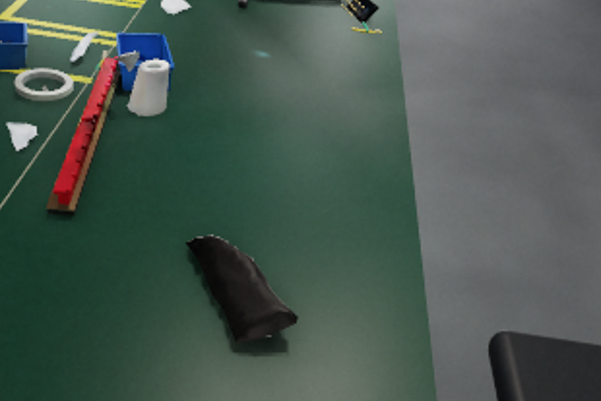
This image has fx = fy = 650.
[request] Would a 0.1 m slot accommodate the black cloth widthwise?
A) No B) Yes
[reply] B
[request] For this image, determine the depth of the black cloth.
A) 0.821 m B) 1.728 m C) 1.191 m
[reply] A
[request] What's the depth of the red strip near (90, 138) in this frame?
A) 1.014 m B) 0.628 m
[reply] A
